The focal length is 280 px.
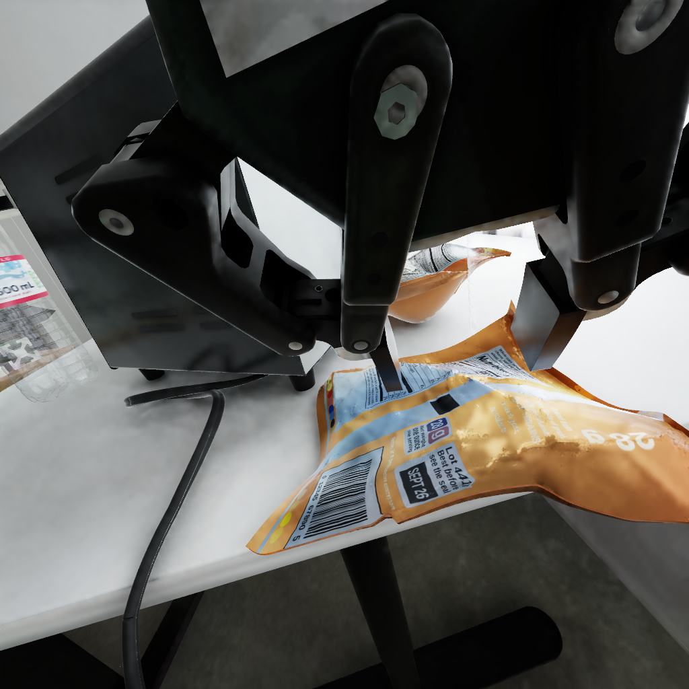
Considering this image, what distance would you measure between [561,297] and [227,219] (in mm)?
92

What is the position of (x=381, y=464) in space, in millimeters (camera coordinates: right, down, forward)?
(13, 41, 95)

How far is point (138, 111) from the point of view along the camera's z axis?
5.38 inches

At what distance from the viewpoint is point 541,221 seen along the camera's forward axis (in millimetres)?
69

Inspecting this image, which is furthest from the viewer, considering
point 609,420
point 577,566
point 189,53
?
point 577,566

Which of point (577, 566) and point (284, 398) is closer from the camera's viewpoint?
point (284, 398)

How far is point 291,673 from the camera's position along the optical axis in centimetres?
60.7

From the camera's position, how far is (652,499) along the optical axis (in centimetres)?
7.4

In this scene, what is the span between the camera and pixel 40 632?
114 mm

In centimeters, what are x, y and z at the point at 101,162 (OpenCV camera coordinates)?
(-13.7, -10.3, 15.9)

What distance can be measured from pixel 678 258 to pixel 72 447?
0.325 metres

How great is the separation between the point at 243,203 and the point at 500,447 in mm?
149

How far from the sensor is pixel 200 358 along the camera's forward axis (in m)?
0.213

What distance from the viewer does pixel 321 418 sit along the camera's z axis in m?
0.163

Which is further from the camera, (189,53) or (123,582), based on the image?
(123,582)

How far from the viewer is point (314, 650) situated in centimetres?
63.2

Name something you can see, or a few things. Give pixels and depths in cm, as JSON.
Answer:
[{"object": "snack bag", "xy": [471, 438], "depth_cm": 8.5}, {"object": "power cord", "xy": [130, 663], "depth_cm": 9.7}]

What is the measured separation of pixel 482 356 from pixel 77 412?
1.122ft
